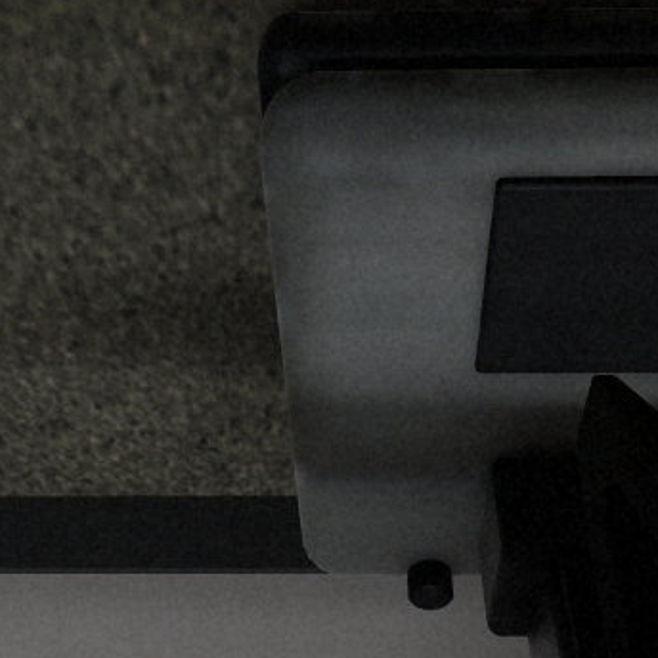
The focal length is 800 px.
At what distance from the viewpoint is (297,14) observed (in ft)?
1.716

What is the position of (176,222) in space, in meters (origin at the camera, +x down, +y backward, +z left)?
(-0.092, -0.706, 0.132)

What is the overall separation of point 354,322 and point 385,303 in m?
0.026

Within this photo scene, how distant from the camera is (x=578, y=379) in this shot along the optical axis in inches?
21.58

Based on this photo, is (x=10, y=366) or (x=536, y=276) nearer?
(x=536, y=276)

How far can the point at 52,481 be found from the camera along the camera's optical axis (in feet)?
3.120

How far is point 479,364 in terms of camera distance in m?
0.534

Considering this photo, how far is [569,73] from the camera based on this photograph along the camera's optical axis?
45.9 centimetres

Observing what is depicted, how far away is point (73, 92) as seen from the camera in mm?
632

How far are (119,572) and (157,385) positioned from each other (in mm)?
228

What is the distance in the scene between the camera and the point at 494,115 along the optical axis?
44.1 centimetres

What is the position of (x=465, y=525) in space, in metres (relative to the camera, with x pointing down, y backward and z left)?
(0.166, -0.663, -0.116)

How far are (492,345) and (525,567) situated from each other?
0.536 ft

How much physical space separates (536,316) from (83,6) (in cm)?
39.0

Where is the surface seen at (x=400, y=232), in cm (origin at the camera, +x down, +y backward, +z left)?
(-5.7, -47.5, -4.3)

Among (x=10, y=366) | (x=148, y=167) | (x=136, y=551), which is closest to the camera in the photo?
(x=148, y=167)

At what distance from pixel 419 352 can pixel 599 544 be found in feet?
1.418

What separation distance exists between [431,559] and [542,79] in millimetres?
426

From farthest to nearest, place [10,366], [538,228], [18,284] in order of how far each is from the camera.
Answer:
[10,366]
[18,284]
[538,228]

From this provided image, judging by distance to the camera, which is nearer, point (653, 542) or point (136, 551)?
point (653, 542)

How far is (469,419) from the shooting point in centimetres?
57.9

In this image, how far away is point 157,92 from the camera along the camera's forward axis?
628 mm

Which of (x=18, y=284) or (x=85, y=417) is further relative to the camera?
(x=85, y=417)
